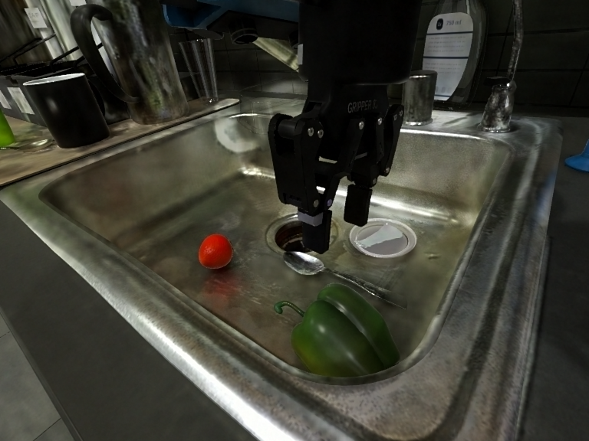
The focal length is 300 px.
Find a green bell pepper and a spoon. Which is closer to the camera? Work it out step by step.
Green bell pepper: pixel (353, 336), depth ≈ 23.1 cm
Spoon: pixel (295, 262), depth ≈ 40.7 cm
Comparison: 23.1 < 40.7
Closer: green bell pepper
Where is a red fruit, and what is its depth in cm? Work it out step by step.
Location: (216, 249)
Edges: (199, 251), (233, 251)
Size in the image = 233 - 199 = 34 px
Actual size ≈ 4.5 cm
Distance = focal length * actual size / size in the image = 300 * 4.5 / 34 = 39.7 cm
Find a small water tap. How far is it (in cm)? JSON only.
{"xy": [499, 106], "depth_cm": 36.4}
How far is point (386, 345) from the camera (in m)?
0.24
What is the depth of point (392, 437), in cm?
12.3
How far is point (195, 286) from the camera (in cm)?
39.1
